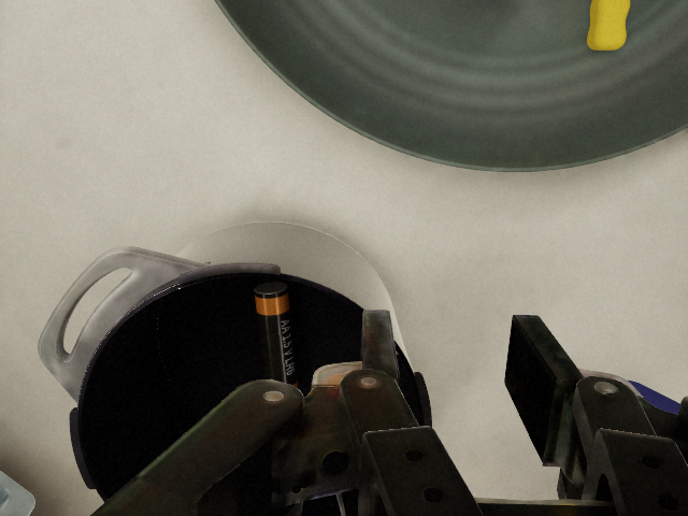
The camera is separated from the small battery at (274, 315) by 26 centimeters.
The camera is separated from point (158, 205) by 26 centimeters.
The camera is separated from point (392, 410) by 11 centimeters.
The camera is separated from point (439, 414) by 30 centimeters.
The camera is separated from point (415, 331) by 29 centimeters.
